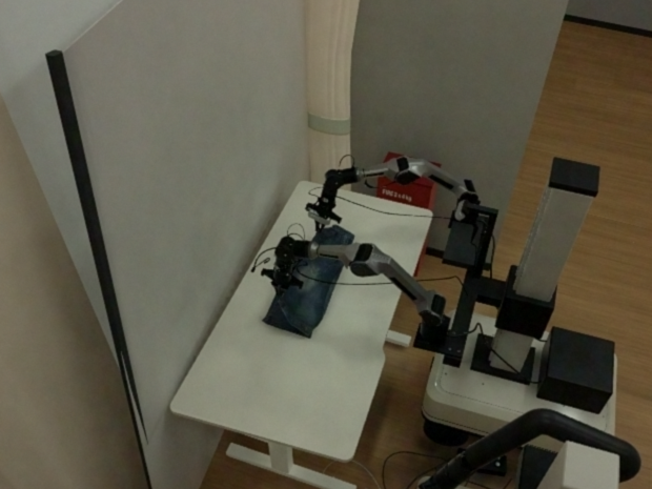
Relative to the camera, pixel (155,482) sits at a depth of 2.03 metres.
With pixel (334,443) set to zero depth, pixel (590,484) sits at -0.87 metres.
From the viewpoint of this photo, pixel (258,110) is 2.36 metres away.
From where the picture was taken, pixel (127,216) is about 1.57 metres away.
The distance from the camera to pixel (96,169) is 1.41 metres.
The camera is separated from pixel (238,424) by 1.94 metres.
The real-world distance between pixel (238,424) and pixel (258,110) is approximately 1.13 metres.
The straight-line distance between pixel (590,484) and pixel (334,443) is 0.99 metres.
